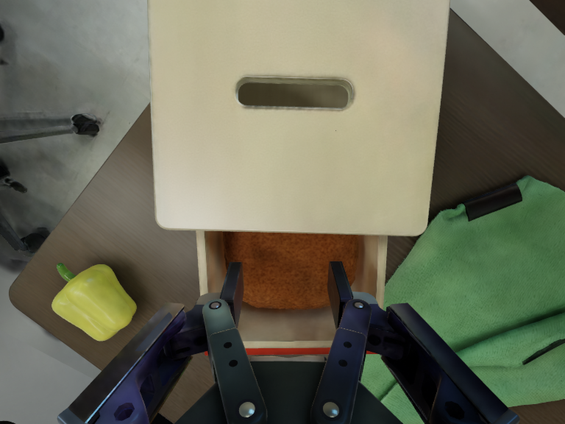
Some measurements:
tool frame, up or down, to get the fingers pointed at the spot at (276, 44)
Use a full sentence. In gripper coordinates, the vertical direction toward the spot at (276, 44) is up.
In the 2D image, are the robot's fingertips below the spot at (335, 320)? Nope.
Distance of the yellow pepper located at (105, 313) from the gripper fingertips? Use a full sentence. Measured from the fingertips, the yellow pepper located at (105, 313) is 16.2 cm away.
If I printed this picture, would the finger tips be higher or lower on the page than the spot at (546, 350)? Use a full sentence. In the picture, the finger tips appear higher than the spot at (546, 350).
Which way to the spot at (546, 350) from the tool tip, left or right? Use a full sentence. For alignment with the spot at (546, 350), the direction of travel is right.
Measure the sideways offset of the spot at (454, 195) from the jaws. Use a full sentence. The lateral offset of the spot at (454, 195) from the gripper fingertips is 15.0 cm right.
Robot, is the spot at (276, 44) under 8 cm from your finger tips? Nope.
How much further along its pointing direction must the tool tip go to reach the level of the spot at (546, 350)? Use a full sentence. The forward offset of the spot at (546, 350) from the gripper's fingertips along the gripper's axis is 4.5 cm.
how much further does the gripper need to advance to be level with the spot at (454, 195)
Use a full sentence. Projected onto the approach axis, the distance from the fingertips to the spot at (454, 195) comes to 9.6 cm.
